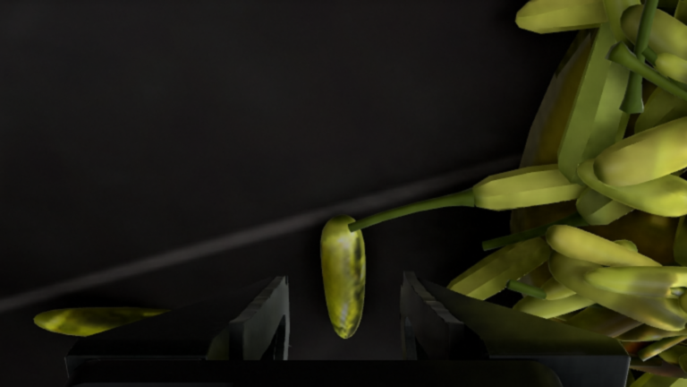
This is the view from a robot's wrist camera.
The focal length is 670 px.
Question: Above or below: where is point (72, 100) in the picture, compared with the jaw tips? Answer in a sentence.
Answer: Point (72, 100) appears above the jaw tips in the picture.

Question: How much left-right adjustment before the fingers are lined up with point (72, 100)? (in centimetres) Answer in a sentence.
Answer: The side-to-side move that centers the gripper on point (72, 100) is 6.8 cm left.

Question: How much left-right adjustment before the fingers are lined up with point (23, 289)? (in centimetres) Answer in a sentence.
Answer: The side-to-side move that centers the gripper on point (23, 289) is 9.5 cm left.

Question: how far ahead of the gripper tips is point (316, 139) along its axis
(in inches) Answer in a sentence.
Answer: The forward distance from the fingertips along the gripper's axis to point (316, 139) is 0.5 in.

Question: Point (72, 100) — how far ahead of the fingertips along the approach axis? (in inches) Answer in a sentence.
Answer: Along the gripper's pointing direction, point (72, 100) lies ahead of the fingertips by 0.4 in.

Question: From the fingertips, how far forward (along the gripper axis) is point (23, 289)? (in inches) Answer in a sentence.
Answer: Counting only the direction the gripper points, point (23, 289) is ahead of the jaw tips by 0.8 in.

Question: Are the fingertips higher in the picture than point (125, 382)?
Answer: Yes.

